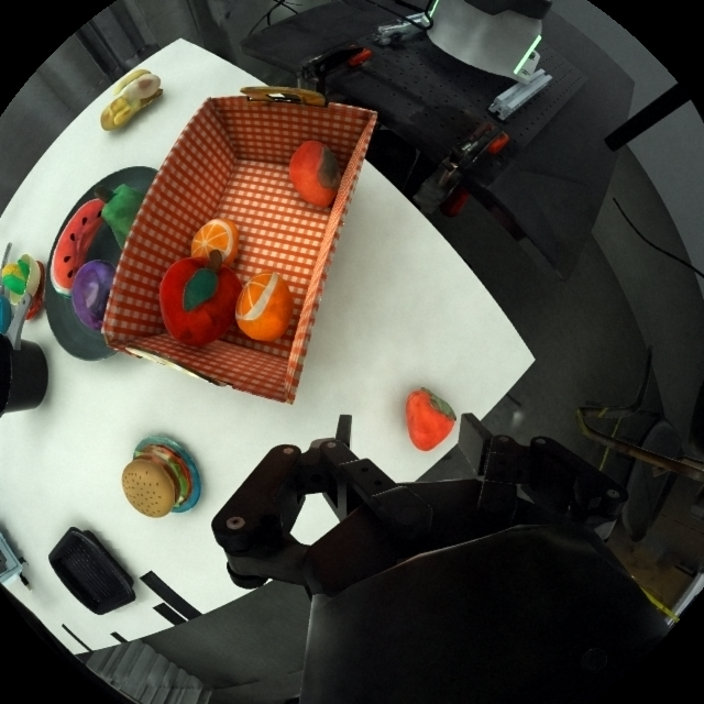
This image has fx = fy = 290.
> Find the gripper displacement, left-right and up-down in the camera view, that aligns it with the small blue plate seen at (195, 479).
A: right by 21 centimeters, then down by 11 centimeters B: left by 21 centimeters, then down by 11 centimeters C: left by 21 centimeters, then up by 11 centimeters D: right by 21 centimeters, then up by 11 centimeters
B
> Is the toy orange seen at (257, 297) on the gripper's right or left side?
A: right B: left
B
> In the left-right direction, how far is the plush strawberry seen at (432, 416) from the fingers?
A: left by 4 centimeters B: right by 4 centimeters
B
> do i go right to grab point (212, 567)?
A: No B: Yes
A
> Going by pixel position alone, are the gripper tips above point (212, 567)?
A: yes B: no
A
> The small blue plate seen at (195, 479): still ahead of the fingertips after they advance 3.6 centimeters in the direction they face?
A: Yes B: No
A
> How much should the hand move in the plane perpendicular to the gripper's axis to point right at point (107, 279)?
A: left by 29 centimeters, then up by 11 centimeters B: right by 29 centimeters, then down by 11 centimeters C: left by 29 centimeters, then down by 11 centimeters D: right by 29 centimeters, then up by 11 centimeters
A
